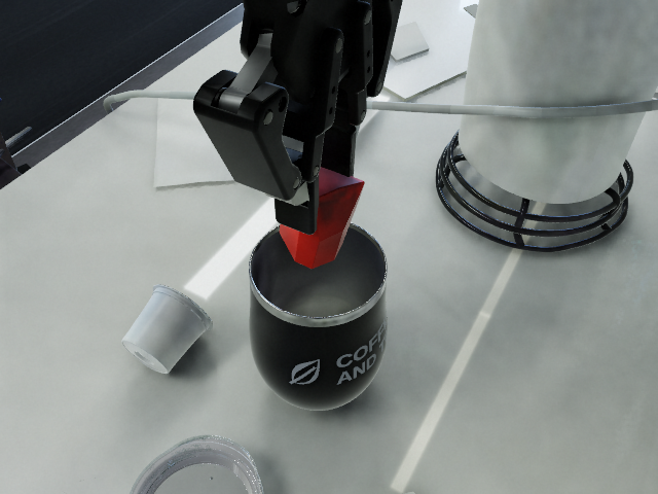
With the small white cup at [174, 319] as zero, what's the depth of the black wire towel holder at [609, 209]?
92 millimetres
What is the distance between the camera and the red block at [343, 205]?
320 millimetres
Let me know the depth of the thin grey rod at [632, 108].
428 millimetres
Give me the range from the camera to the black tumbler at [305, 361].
358 millimetres
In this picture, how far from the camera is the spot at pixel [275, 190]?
257 millimetres
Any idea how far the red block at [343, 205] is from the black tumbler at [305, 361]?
97 millimetres
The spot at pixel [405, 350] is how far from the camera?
459 millimetres
